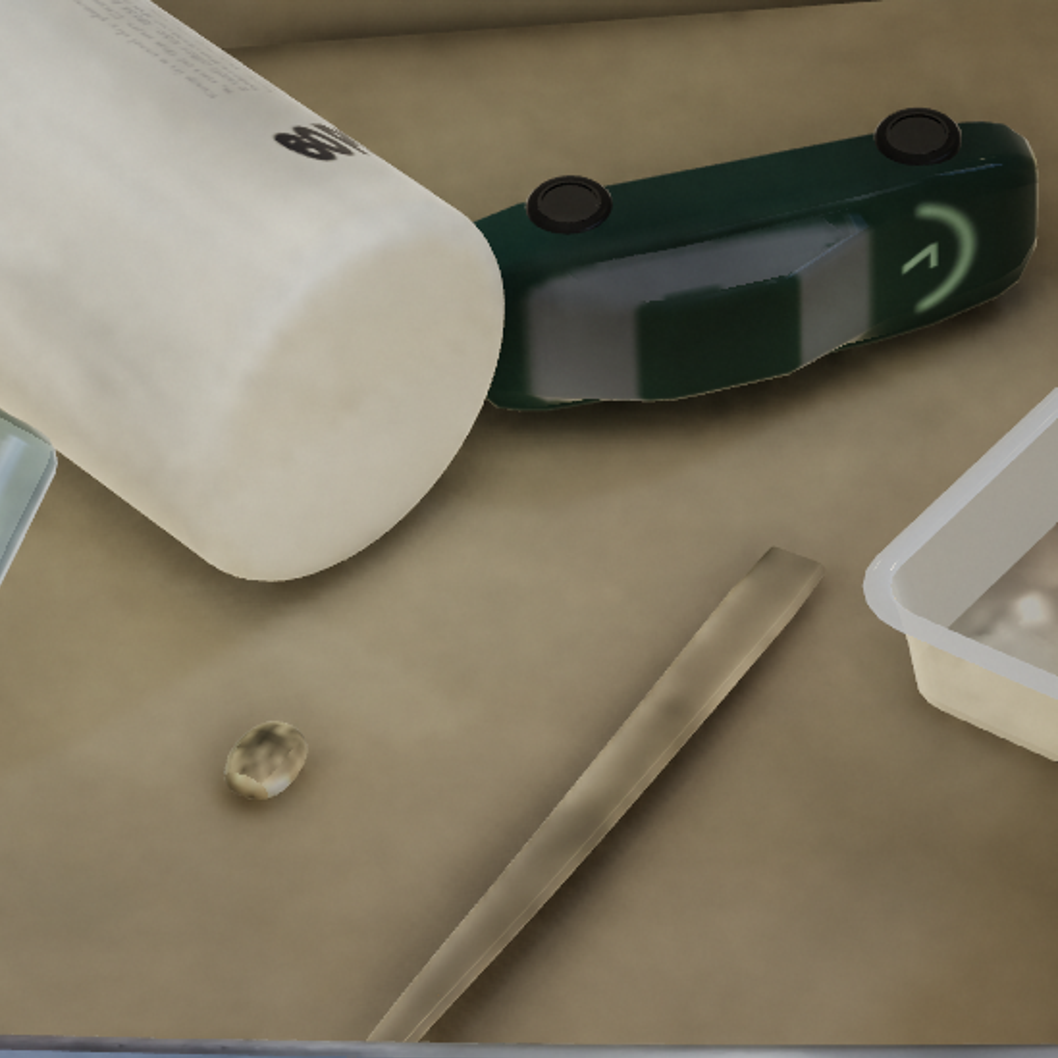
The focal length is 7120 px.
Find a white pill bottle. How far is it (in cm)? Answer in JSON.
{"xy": [303, 324], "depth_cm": 81.8}
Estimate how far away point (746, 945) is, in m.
0.803
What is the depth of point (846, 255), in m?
0.853
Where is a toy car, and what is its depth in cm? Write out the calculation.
Pixel: (733, 303)
Opposite edges: (738, 160), (780, 375)
Size in the image = √((780 - 738)² + (375 - 160)²) = 219 px
Real size ≈ 2.6 cm
Distance from the camera = focal length · real size / size in the image = 7120 · 2.6 / 219 = 84.5 cm
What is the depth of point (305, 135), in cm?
83.4
